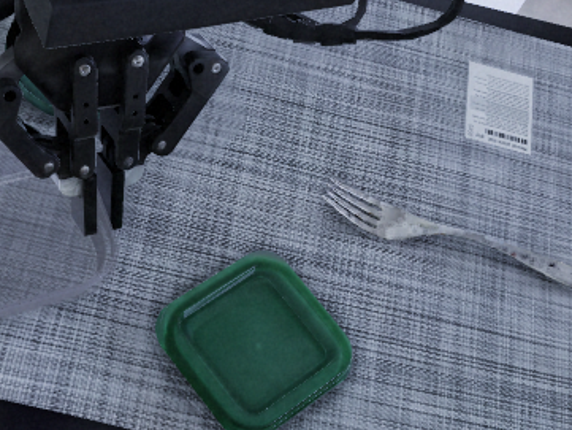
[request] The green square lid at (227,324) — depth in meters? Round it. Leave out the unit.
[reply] 0.56
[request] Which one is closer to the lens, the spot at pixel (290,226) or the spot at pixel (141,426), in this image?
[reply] spot at pixel (141,426)
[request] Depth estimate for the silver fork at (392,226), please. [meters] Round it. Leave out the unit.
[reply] 0.62
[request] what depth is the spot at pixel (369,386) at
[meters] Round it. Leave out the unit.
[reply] 0.57
